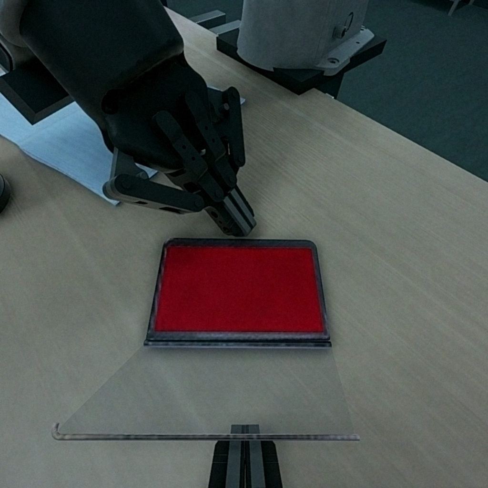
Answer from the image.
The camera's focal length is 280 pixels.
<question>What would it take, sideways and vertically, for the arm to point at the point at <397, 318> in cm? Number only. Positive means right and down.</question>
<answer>11.2, -4.2</answer>
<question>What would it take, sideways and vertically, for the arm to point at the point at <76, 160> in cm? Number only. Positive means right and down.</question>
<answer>-16.7, -17.7</answer>
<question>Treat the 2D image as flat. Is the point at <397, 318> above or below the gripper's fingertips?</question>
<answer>above</answer>
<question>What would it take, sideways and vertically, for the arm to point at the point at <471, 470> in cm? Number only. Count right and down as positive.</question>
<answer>12.8, 3.0</answer>
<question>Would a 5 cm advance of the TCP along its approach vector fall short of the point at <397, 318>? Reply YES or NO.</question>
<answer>YES</answer>
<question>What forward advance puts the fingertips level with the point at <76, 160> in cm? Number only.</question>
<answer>15.4</answer>
